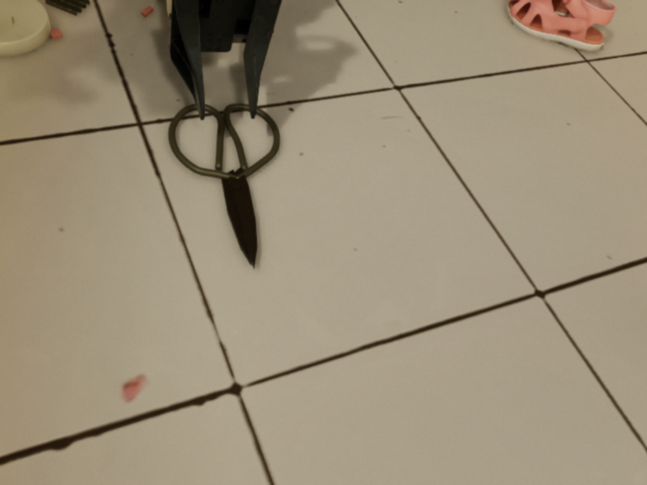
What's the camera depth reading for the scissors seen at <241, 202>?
0.604 metres.

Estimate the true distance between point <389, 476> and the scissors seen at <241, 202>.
0.276 metres.

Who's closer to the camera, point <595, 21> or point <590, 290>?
Point <590, 290>.

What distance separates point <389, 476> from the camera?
0.480 metres.

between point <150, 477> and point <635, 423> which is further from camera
Point <635, 423>.

